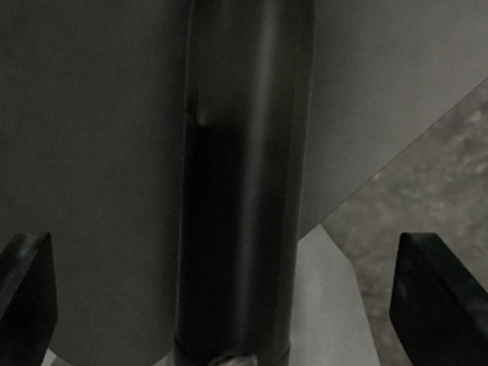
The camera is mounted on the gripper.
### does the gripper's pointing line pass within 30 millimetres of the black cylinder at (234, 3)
No

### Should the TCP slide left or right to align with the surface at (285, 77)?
right

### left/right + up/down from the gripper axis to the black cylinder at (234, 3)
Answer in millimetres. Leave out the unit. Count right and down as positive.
(6, -50)

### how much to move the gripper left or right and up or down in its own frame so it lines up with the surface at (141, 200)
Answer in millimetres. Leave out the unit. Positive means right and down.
(-24, 25)

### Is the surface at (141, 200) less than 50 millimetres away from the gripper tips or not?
No

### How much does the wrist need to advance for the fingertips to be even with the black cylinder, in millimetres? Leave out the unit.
48

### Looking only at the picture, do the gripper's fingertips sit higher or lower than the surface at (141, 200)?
Lower

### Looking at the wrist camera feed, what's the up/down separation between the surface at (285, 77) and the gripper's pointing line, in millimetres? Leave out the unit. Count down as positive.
-30

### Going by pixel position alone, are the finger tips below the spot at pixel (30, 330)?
No

